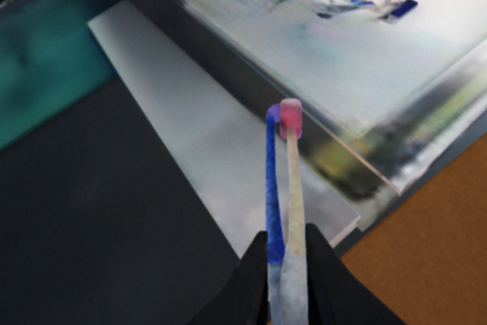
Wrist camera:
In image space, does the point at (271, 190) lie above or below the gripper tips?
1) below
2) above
2
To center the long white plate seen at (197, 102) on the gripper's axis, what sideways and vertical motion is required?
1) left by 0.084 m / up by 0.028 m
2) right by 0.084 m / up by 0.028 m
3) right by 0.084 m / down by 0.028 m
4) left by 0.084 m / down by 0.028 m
4
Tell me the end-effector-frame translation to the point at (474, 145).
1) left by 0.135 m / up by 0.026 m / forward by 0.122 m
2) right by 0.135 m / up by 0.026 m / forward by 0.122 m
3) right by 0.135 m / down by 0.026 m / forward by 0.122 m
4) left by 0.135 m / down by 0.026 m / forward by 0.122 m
3
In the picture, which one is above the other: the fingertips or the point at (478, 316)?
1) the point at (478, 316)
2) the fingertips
2
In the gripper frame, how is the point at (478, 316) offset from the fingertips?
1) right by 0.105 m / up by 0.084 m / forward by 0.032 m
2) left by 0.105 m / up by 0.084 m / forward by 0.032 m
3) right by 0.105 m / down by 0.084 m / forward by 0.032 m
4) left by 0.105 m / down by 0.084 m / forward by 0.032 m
3
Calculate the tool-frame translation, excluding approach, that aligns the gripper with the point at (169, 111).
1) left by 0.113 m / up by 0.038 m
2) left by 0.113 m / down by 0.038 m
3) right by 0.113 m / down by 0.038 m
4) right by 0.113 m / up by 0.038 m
2
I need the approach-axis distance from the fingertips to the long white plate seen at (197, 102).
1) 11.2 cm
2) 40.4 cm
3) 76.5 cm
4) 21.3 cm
4
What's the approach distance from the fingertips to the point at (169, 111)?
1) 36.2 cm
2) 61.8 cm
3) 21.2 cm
3
